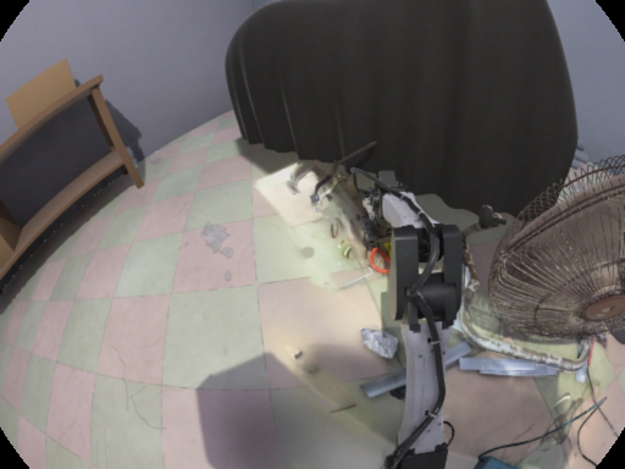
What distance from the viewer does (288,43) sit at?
820 mm

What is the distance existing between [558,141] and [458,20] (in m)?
0.465

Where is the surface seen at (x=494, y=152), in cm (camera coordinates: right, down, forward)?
(54.8, -24.7, 59.4)

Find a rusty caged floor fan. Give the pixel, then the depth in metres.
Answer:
(578, 238), 0.196 metres

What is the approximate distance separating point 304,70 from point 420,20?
0.511 meters

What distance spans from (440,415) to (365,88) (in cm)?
92.7

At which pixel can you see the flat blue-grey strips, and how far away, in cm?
[521, 370], 38.1 cm

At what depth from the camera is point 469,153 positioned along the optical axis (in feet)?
2.098

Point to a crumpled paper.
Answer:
(379, 342)

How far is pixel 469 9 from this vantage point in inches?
14.46

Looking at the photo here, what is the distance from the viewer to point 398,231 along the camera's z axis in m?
0.301

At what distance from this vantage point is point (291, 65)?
2.875 feet

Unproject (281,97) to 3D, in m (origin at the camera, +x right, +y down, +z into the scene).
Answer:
(-0.143, -0.633, 1.043)

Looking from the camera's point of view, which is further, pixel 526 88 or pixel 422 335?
pixel 526 88

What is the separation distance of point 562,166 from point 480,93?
0.410 meters

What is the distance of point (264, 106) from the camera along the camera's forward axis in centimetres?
114.3

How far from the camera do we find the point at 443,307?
285 millimetres

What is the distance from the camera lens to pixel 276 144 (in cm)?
125.3

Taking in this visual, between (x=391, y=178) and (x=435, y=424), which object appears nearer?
(x=435, y=424)

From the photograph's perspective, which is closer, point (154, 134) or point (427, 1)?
point (427, 1)
